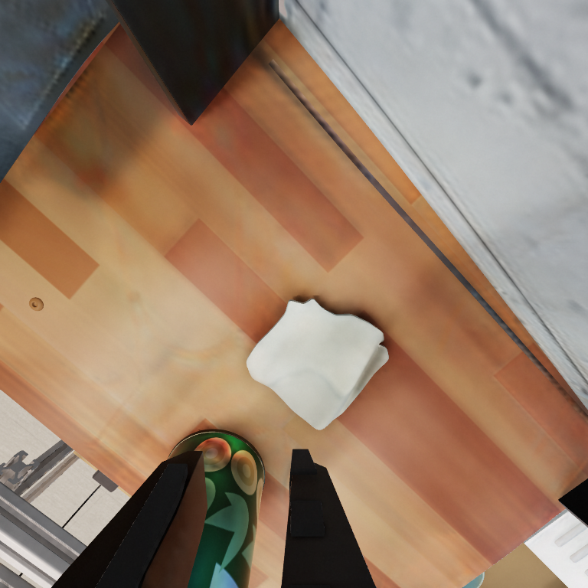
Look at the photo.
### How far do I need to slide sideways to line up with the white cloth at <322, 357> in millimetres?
right 30 millimetres

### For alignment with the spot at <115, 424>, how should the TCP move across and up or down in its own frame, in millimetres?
left 101 millimetres; down 36 millimetres

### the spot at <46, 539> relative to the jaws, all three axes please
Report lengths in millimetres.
left 181 millimetres; down 149 millimetres; forward 94 millimetres

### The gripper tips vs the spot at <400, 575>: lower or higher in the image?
higher

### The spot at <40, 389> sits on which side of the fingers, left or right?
left

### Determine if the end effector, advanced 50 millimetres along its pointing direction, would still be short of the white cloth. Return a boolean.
true

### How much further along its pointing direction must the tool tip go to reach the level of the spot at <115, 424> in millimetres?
around 76 millimetres

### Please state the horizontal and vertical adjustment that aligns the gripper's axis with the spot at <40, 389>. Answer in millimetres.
left 145 millimetres; down 12 millimetres

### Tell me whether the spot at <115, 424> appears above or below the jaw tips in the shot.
above

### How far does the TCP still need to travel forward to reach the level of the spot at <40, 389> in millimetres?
around 76 millimetres

